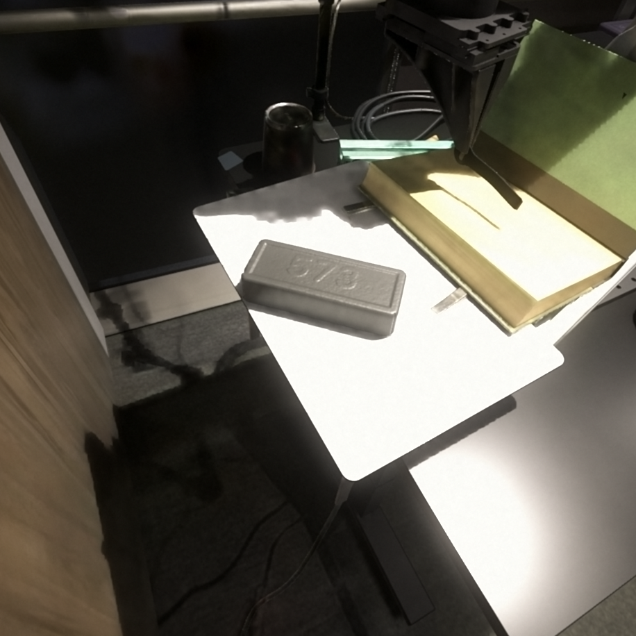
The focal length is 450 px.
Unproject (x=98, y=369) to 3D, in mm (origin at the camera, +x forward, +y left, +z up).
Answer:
(1269, 606, -141)

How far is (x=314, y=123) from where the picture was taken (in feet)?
2.114

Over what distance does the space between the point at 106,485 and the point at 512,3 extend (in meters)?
1.796

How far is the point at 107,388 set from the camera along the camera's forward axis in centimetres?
131.8

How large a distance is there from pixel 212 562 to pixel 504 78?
1.203 m

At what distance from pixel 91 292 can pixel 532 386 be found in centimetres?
162.5

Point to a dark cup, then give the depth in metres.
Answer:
[280, 162], 0.544 metres

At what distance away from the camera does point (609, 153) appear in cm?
39.9

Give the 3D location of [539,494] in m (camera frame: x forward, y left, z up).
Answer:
(0.343, -0.169, -0.134)

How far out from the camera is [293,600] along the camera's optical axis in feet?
3.633

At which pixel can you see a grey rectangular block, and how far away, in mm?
(381,289), 350 mm

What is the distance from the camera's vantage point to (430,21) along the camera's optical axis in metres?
0.326

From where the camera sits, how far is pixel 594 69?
0.403 m

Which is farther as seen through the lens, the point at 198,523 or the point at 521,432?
the point at 198,523

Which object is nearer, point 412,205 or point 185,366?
point 412,205

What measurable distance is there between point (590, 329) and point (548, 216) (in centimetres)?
12.2

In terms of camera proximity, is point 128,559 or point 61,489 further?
point 128,559

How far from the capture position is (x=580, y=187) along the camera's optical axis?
16.42 inches

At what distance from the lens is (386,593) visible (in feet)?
3.703
